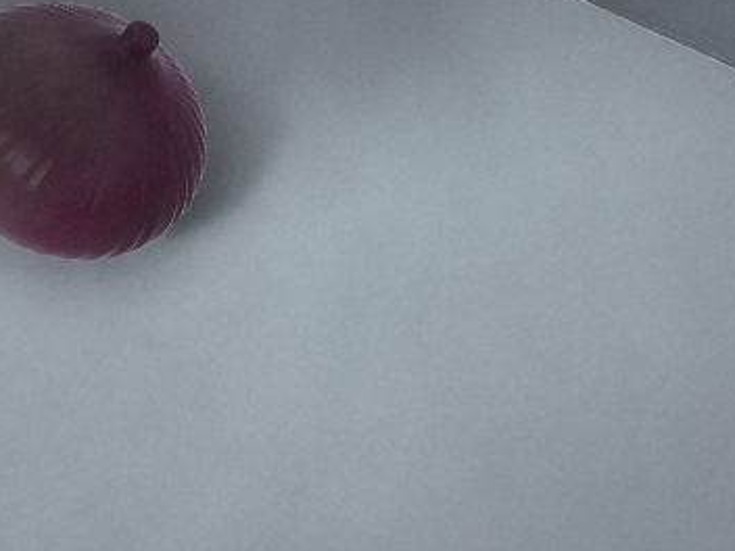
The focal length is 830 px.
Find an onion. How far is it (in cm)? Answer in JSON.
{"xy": [65, 88], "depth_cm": 20.3}
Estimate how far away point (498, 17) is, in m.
0.32
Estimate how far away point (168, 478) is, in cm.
23.0
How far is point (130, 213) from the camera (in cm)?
21.1
